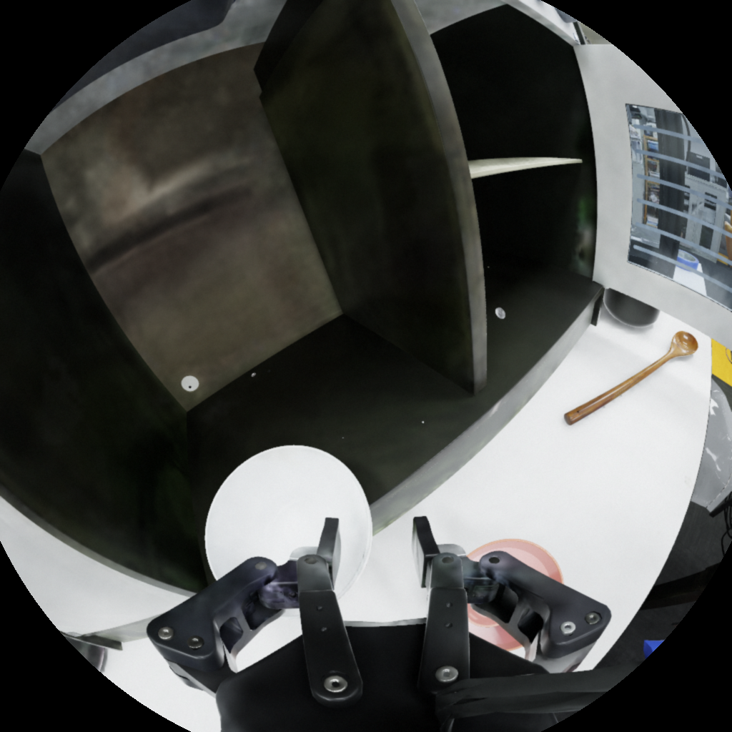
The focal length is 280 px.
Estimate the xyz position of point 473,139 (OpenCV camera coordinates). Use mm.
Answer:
(178, -376, 332)

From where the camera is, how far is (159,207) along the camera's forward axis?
0.731ft

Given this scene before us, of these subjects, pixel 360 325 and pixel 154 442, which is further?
pixel 360 325

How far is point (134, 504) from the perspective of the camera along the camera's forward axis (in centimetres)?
14.2

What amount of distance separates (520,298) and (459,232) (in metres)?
0.232

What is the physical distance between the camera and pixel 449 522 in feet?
0.749

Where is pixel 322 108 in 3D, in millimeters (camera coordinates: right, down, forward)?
(-36, -210, 157)

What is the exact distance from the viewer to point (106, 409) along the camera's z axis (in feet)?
0.551

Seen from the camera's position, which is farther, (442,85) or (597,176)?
(597,176)

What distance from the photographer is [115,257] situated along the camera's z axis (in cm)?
21.7

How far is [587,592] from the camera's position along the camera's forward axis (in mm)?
126

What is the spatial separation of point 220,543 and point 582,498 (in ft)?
1.030

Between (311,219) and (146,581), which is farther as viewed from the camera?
(311,219)

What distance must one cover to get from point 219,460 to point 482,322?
0.288 metres

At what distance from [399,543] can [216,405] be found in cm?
28.4

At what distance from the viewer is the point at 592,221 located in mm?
259

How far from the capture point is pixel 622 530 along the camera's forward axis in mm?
149
